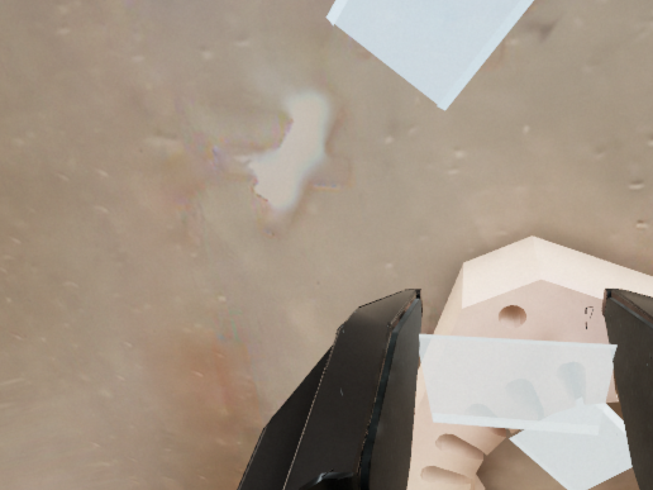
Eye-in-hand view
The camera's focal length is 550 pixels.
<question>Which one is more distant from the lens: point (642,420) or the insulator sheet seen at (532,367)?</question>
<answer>the insulator sheet seen at (532,367)</answer>
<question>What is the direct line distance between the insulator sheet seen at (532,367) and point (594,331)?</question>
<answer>approximately 34 millimetres</answer>
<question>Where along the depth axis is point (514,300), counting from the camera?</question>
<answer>approximately 121 millimetres</answer>
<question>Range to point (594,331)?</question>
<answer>approximately 119 millimetres</answer>
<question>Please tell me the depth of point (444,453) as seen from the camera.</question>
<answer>approximately 148 millimetres</answer>
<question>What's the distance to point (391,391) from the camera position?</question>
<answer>approximately 70 millimetres</answer>
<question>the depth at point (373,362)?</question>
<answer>approximately 70 millimetres</answer>
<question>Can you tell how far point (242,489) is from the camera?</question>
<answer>approximately 64 millimetres</answer>
